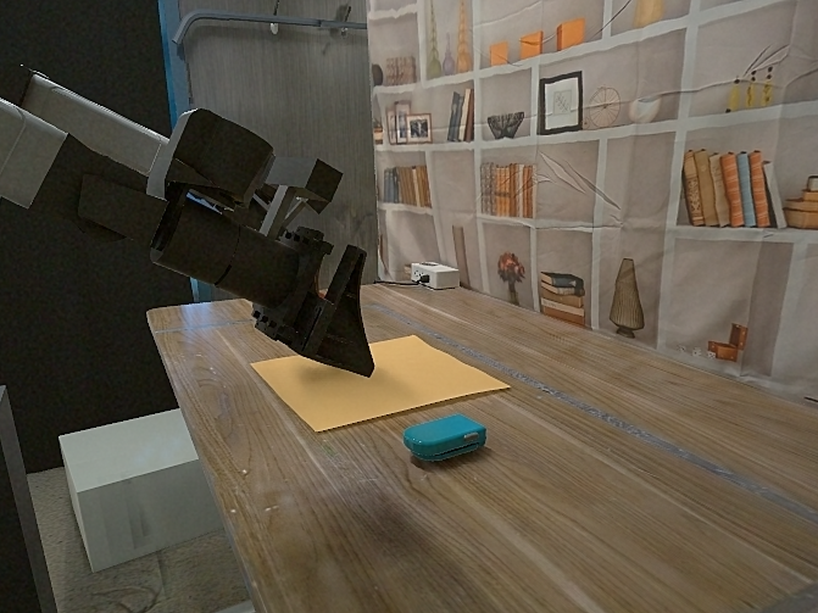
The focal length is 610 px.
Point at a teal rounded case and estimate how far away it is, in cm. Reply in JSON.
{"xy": [429, 446], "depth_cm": 65.3}
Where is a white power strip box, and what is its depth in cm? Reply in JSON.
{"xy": [428, 273], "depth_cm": 153.9}
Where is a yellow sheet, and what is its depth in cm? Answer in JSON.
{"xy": [309, 394], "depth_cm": 86.9}
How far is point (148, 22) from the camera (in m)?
2.207
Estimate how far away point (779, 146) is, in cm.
80.8
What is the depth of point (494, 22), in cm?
122.9
